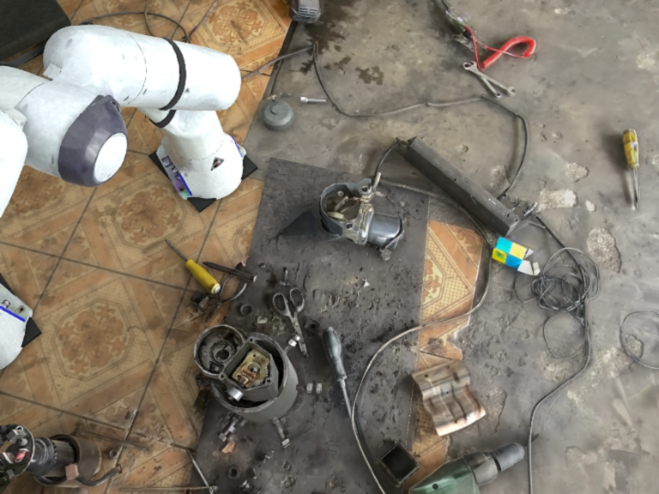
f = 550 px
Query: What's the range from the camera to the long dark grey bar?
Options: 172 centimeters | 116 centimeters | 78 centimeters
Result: 116 centimeters
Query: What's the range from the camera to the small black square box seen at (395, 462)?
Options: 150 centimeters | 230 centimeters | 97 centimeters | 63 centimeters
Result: 97 centimeters
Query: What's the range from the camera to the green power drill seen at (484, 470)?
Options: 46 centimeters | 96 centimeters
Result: 96 centimeters
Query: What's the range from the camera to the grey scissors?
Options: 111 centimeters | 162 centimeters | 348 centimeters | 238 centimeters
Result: 111 centimeters
